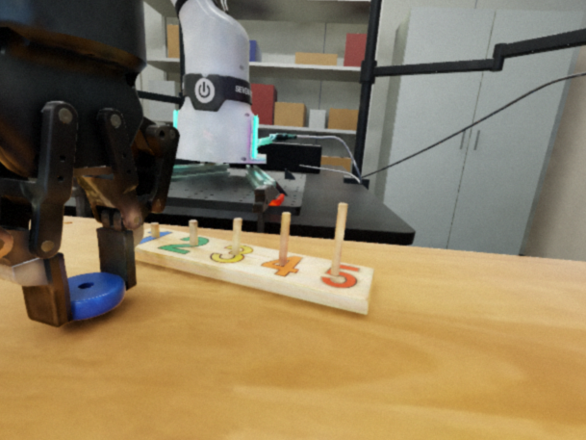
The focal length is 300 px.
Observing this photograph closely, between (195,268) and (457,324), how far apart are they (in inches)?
7.21

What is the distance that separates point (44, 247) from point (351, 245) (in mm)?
258

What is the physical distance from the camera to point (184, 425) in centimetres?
11.1

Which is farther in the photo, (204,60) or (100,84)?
(204,60)

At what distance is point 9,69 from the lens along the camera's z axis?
0.11m

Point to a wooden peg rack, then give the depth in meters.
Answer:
(357, 280), 0.211 meters

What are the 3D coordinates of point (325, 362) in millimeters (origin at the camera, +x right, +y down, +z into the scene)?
(16, 70, 147)

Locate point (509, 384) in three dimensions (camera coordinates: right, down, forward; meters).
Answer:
(0.102, 0.077, 0.141)

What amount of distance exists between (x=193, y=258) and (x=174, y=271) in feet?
0.07

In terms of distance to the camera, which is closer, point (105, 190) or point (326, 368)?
point (326, 368)

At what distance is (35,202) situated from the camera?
5.05 inches

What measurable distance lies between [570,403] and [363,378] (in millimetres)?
90

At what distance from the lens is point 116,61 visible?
0.14m

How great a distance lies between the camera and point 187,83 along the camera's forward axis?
498 mm

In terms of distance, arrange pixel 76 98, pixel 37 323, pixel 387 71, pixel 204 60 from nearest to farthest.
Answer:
pixel 76 98 → pixel 37 323 → pixel 204 60 → pixel 387 71

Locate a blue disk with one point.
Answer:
[104,296]

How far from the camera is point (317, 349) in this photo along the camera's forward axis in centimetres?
15.5

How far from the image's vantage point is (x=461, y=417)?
12.1 cm

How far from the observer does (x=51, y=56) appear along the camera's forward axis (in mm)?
125
